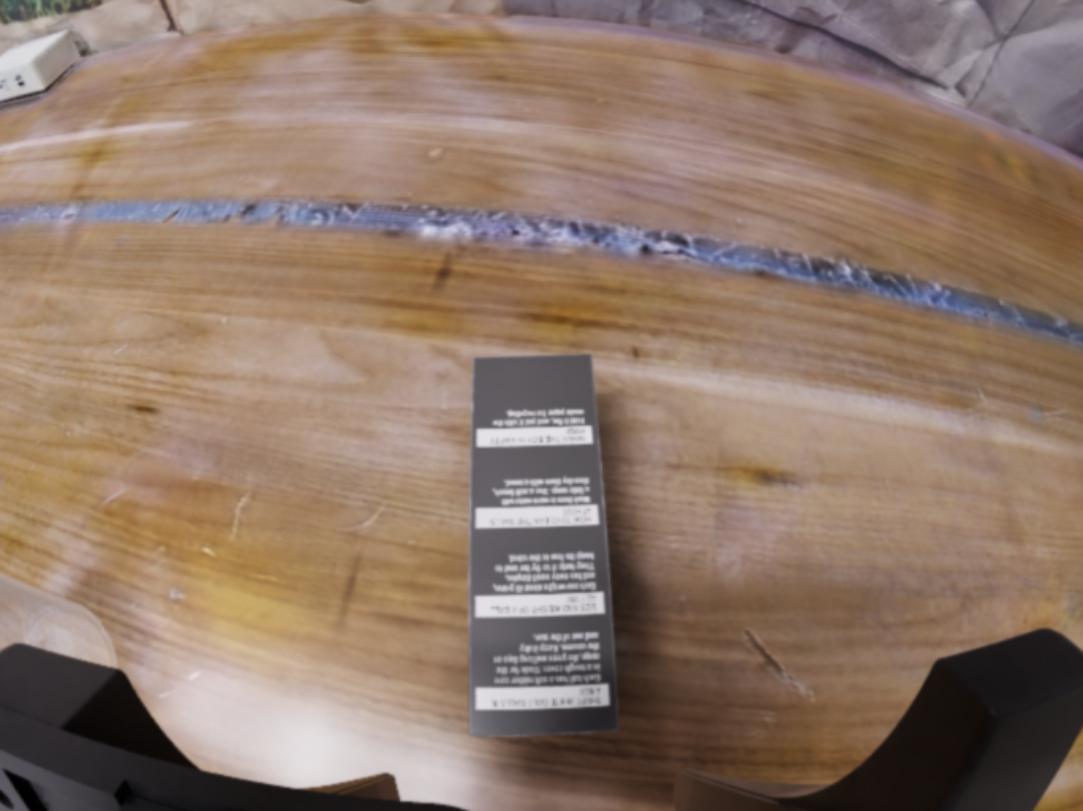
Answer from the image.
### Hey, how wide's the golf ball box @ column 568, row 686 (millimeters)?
approximately 43 millimeters

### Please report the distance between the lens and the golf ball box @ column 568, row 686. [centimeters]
approximately 15.9 centimeters

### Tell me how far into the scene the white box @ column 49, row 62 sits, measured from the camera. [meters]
approximately 0.448 meters

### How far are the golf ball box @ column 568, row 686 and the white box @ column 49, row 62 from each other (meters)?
approximately 0.776 meters

